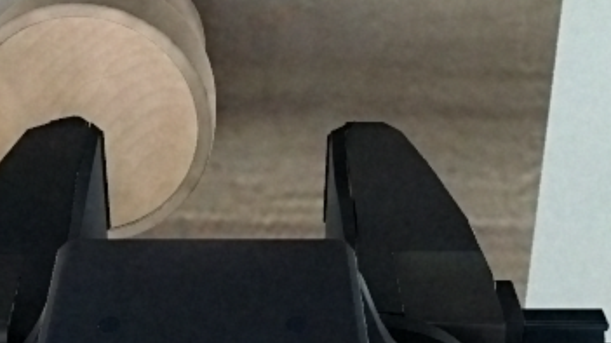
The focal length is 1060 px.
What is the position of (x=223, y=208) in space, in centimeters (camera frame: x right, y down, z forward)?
(-2.0, 0.9, 26.3)

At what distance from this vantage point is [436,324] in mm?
126

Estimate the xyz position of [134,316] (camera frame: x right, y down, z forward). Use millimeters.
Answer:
(-15, 13, 93)

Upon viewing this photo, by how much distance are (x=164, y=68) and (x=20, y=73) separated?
2.9 cm

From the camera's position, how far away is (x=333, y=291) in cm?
9.7

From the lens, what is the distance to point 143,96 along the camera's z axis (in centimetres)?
22.1

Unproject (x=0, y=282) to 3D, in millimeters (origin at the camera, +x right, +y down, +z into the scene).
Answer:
(-37, 14, 129)

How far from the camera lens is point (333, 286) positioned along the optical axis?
97 mm

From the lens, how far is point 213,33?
0.247 meters

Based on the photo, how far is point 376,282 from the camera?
5.19 inches

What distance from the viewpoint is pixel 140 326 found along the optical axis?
0.092 metres

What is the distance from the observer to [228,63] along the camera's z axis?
0.819 feet

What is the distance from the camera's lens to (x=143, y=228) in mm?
201
